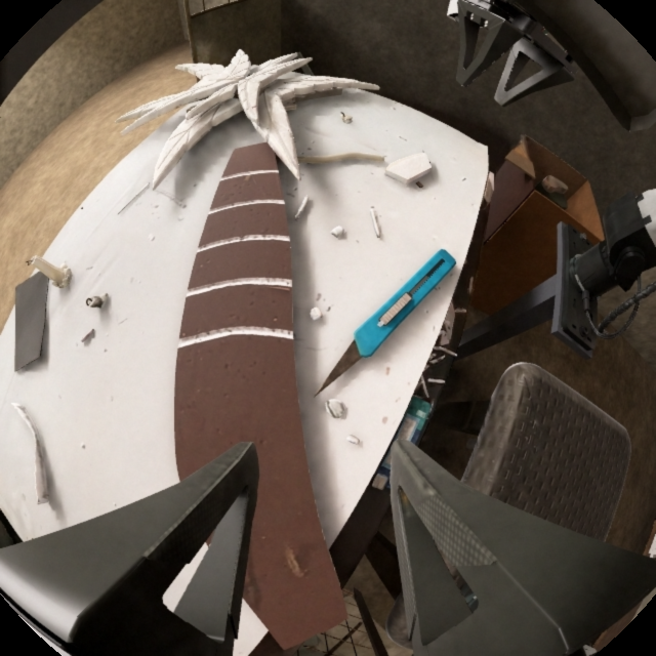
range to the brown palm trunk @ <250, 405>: 21.7 cm.
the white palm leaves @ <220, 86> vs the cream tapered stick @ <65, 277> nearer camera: The cream tapered stick.
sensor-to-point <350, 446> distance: 22.8 cm.
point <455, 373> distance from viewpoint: 81.4 cm.
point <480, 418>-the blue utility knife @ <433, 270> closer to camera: The blue utility knife @ <433, 270>.
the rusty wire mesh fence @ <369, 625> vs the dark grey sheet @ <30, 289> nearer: The dark grey sheet.
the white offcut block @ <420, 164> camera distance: 32.1 cm.
